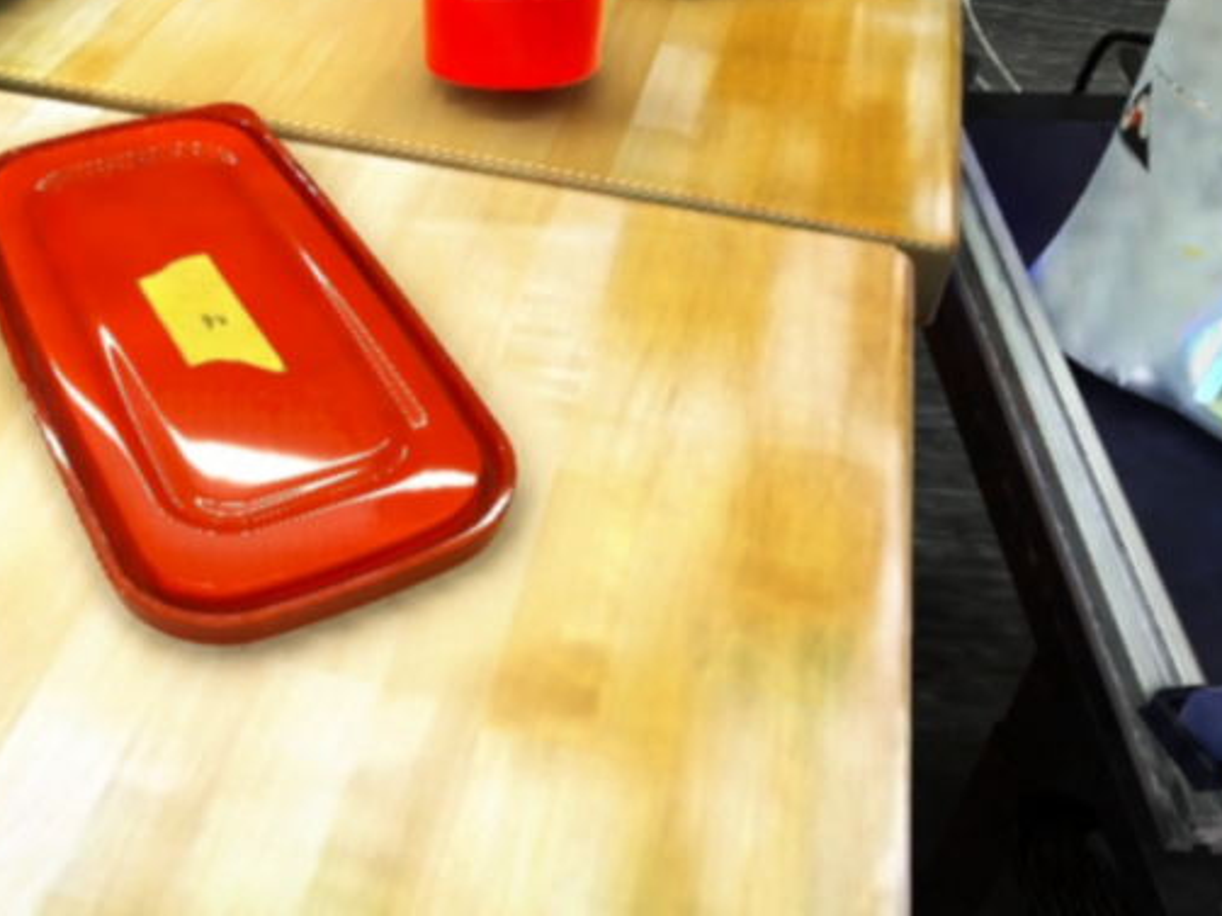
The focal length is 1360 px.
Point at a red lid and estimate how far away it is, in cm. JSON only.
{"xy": [261, 479], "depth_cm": 36.5}
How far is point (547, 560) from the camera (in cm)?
36.4
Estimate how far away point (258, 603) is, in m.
0.343
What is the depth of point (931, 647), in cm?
155.0
